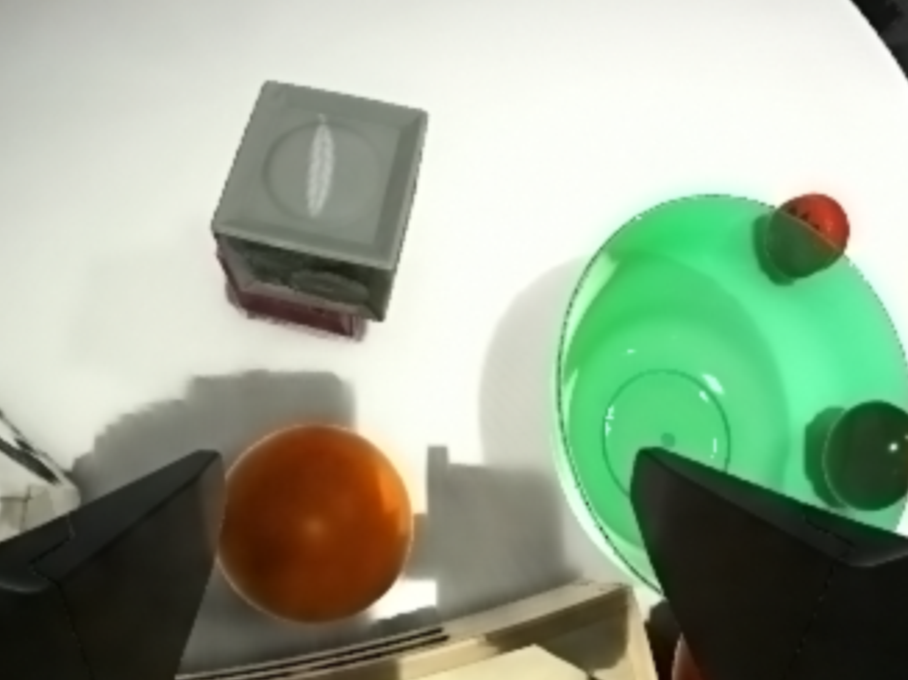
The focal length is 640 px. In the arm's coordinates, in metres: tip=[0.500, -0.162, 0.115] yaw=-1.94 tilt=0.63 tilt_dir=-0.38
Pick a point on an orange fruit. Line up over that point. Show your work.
Orange fruit: at (304, 562)
Spot straight below the gripper: (405, 513)
Error right in the picture ≈ -0.030 m
Error up in the picture ≈ -0.016 m
Picture right, in the arm's axes = (cos(yaw), sin(yaw)) = (cos(-1.94), sin(-1.94)) = (-0.361, -0.933)
Picture up, in the arm's axes = (-sin(yaw), cos(yaw)) = (0.933, -0.361)
Move = error right × picture right + error up × picture up = -0.030 × (-0.361, -0.933) + (-0.016) × (0.933, -0.361) = (-0.004, 0.034) m
New position = tip + move = (0.500, -0.162) + (-0.004, 0.034) = (0.496, -0.128) m
Distance to move = √((-0.004)² + 0.034²) = 0.034 m
Lined up to begin with (within 0.02 m)? 0.034 ≥ 0.02, so no
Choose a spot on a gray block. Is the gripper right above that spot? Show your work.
Gray block: at (331, 242)
Spot straight below the gripper: (405, 513)
Error right in the picture ≈ -0.022 m
Error up in the picture ≈ 0.072 m
Picture right, in the arm's axes = (cos(yaw), sin(yaw)) = (cos(-1.94), sin(-1.94)) = (-0.361, -0.933)
Picture up, in the arm's axes = (-sin(yaw), cos(yaw)) = (0.933, -0.361)
Move = error right × picture right + error up × picture up = -0.022 × (-0.361, -0.933) + 0.072 × (0.933, -0.361) = (0.075, -0.005) m
New position = tip + move = (0.500, -0.162) + (0.075, -0.005) = (0.575, -0.167) m
Distance to move = √(0.075² + (-0.005)²) = 0.075 m
Lined up (within 0.02 m)? 0.075 ≥ 0.02, so no
